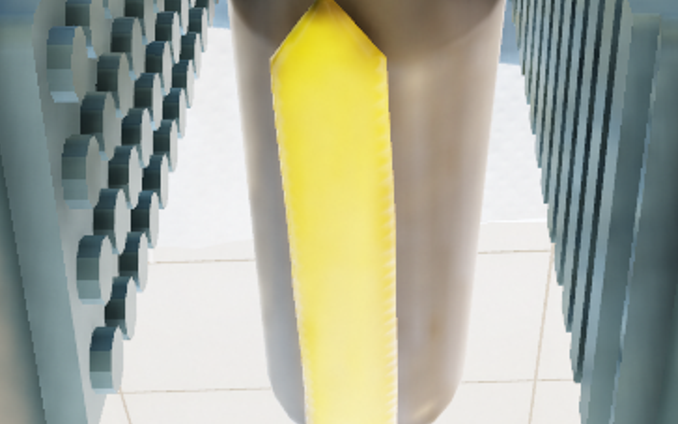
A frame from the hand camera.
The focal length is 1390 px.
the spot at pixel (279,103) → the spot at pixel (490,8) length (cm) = 1.8
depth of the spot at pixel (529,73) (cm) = 9.3
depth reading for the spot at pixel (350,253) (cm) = 12.2
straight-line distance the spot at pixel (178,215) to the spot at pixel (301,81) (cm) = 15.1
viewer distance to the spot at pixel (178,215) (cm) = 25.3
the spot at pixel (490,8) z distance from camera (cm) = 10.9
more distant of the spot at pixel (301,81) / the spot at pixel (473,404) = spot at pixel (473,404)
